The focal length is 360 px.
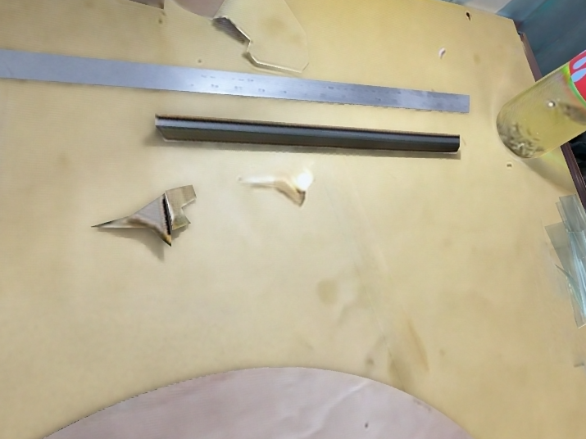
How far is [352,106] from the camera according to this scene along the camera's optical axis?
1.393 ft

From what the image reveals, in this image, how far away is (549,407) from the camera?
397 mm

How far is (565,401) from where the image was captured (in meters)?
0.41

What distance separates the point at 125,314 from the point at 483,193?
0.43 meters

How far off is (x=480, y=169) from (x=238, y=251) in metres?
0.34

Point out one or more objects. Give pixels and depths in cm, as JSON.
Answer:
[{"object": "jagged beige-grey scrap", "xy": [145, 215], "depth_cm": 29.7}, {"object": "dark grey strip", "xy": [202, 127], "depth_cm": 32.7}, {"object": "steel ruler", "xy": [74, 67], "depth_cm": 31.8}]

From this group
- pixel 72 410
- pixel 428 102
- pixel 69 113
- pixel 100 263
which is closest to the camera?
pixel 72 410

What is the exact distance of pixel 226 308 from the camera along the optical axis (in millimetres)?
307

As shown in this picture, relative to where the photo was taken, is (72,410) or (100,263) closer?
(72,410)

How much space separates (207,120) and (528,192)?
43.3 centimetres

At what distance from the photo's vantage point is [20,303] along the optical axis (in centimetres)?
25.7

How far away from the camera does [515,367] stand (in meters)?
0.40

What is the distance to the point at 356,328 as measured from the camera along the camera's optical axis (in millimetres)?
344

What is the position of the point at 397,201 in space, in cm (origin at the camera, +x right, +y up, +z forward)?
(11.8, 2.0, 40.7)

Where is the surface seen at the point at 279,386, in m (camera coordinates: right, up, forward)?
(-0.011, -0.139, 0.299)

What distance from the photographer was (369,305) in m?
0.36

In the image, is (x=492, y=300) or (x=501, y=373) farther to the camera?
(x=492, y=300)

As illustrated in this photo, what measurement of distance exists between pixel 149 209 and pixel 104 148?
6.9 cm
